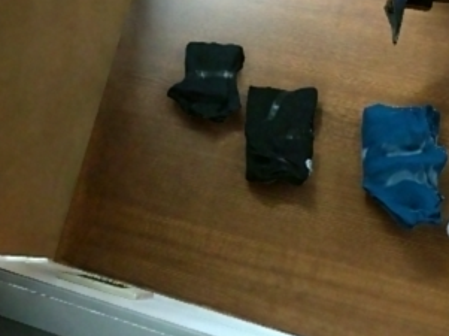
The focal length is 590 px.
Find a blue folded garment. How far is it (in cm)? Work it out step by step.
Pixel: (402, 141)
Edges: (404, 107), (404, 229)
Apparent size = 229 - 107 = 122 px
Physical size ~ 21.6 cm
Distance = focal length * physical size / apparent size = 590 * 21.6 / 122 = 104.5 cm
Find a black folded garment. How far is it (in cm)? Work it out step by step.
Pixel: (276, 118)
Edges: (244, 132), (314, 137)
Apparent size = sqrt((314 - 244)**2 + (137 - 132)**2) = 70 px
Physical size ~ 12.8 cm
Distance = focal length * physical size / apparent size = 590 * 12.8 / 70 = 107.9 cm
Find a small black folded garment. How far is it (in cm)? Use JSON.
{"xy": [209, 67], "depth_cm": 118.0}
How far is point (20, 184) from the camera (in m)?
0.960
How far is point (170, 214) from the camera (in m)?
1.156
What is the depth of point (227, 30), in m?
1.225
